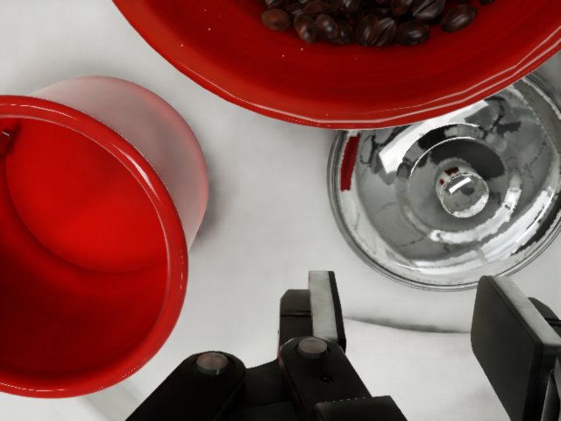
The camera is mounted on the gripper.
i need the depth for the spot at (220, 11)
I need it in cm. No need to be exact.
20cm

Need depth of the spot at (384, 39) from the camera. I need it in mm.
205mm

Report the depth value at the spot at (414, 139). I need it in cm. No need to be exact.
23cm

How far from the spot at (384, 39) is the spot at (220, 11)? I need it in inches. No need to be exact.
2in

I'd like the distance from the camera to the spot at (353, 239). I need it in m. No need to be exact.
0.26m

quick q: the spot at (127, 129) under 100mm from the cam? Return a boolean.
False

